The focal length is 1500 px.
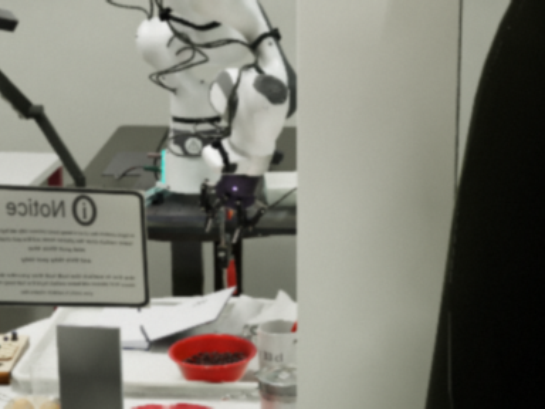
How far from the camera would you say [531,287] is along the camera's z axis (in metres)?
1.52

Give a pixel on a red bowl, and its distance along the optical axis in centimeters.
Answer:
(229, 344), 281.6 centimeters

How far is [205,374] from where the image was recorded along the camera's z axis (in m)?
2.69

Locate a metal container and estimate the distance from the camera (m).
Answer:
(277, 389), 2.506 m

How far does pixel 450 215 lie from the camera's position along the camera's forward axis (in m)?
1.60

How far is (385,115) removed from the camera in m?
1.58

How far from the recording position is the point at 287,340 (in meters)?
2.72

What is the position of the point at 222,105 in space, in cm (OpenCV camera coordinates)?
(-9.4, -18.4, 279.5)

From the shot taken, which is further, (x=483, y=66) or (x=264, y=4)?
(x=264, y=4)

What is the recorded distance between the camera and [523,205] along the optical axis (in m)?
1.50

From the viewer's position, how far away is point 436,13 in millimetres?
1547

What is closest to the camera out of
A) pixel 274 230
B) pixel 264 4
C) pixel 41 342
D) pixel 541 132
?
pixel 541 132

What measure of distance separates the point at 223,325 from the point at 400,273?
1.44 m

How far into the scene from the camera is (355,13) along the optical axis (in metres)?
1.56

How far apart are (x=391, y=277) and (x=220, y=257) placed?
1.61 metres

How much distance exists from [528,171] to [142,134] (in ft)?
8.81

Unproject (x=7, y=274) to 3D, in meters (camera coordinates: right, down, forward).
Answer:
(-0.280, 0.074, 1.583)

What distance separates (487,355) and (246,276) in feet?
10.04

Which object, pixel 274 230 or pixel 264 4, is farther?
pixel 264 4
